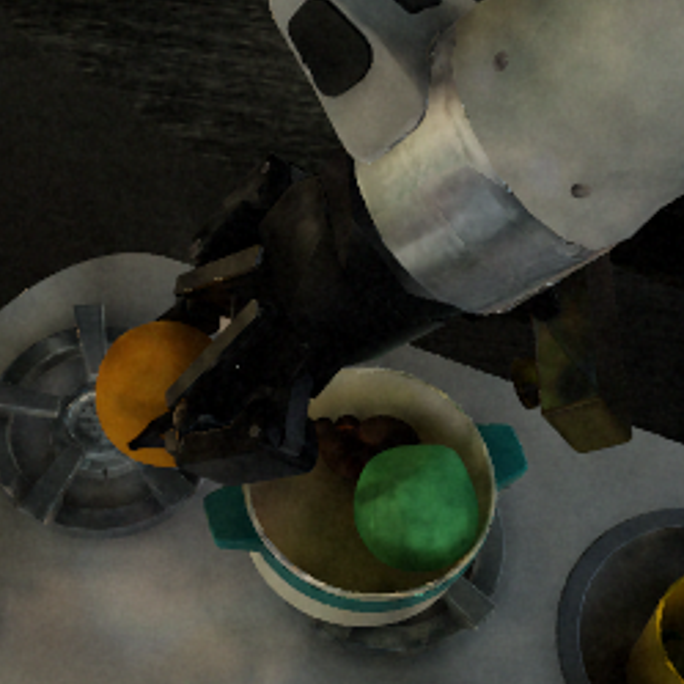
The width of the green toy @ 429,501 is 5.9 centimeters.
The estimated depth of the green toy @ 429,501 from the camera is 58.2 centimeters.
